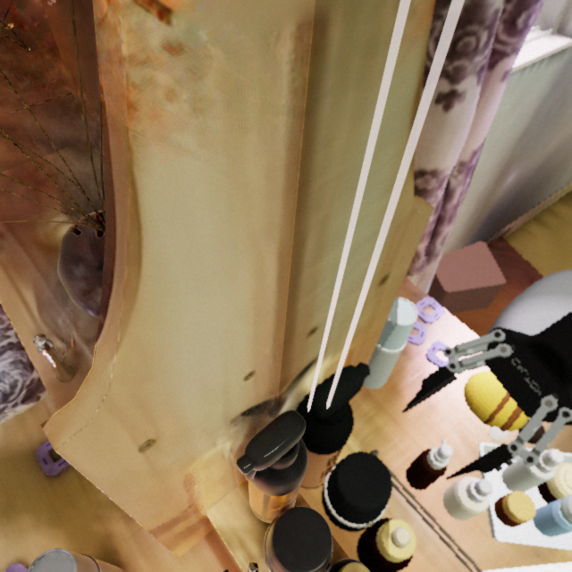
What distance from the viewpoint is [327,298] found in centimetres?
21.9

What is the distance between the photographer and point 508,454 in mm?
167

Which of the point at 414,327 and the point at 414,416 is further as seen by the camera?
the point at 414,416

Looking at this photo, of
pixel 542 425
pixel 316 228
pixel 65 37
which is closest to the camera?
pixel 542 425

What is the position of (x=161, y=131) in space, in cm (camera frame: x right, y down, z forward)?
(-3.6, -4.5, 12.9)

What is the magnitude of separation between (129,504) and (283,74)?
0.960 feet

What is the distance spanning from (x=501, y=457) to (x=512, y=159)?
0.12 metres

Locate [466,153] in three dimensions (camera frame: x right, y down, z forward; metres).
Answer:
(0.049, -0.036, 0.119)

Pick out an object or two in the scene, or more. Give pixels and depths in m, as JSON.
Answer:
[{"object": "orange black pump bottle", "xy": [273, 477], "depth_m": 0.335}]

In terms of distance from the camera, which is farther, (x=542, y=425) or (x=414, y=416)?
(x=414, y=416)

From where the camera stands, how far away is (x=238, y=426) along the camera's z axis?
349 mm

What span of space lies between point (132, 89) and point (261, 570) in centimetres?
45.9

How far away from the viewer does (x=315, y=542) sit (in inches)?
14.87

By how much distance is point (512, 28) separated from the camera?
0.10m

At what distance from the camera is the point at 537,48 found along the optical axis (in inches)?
3.69

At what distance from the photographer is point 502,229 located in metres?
0.12

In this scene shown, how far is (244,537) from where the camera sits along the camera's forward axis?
1.475ft

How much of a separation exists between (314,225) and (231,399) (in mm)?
157
